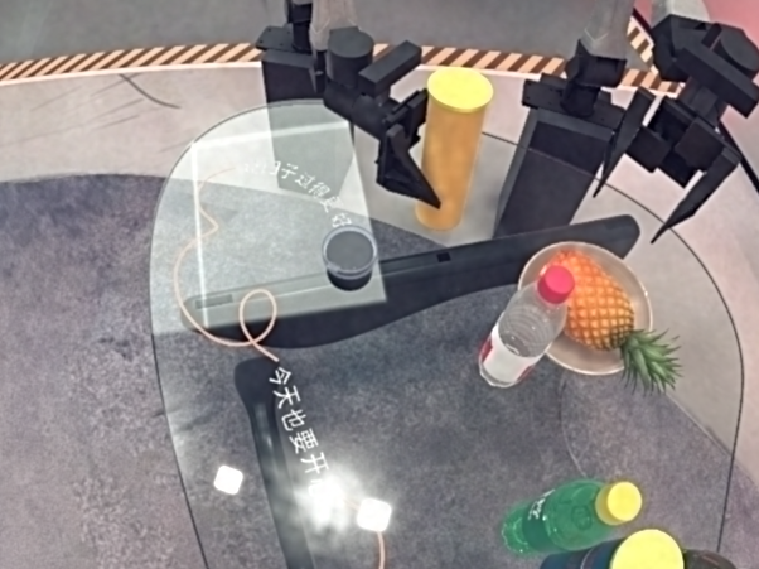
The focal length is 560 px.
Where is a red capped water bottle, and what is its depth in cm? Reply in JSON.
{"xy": [532, 316], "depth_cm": 51.3}
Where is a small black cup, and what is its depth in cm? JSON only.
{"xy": [357, 246], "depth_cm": 69.2}
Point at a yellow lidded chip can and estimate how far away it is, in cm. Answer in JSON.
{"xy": [459, 135], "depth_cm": 59.4}
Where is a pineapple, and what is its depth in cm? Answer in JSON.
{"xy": [593, 298], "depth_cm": 61.6}
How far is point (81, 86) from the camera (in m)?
1.51
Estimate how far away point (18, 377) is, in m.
1.05
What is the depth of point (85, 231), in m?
1.24
